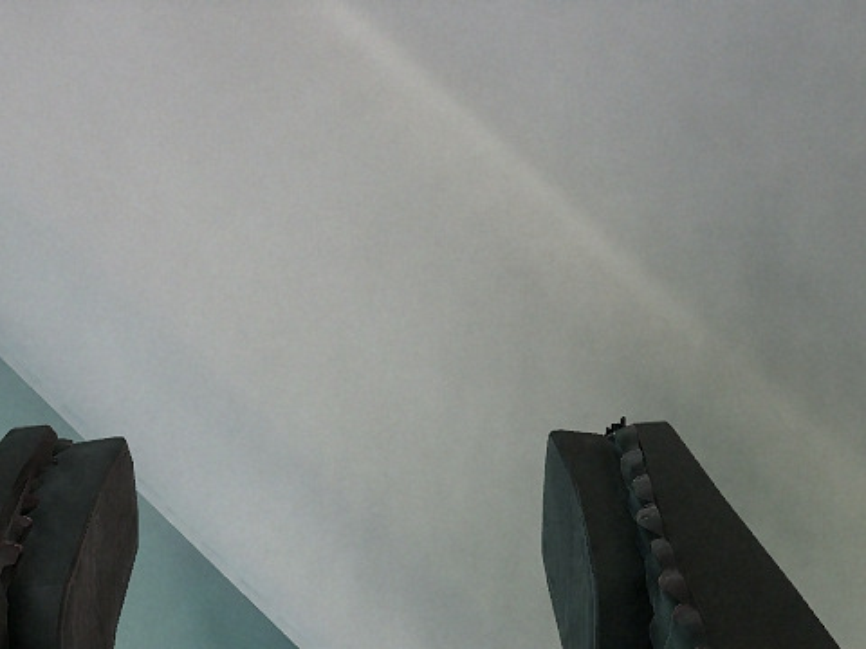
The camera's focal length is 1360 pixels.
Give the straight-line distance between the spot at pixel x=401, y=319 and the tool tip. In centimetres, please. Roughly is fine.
23

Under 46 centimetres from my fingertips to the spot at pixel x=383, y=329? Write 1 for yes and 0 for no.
1

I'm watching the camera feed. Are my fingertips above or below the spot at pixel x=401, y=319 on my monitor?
below

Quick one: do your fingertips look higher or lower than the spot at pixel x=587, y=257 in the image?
lower

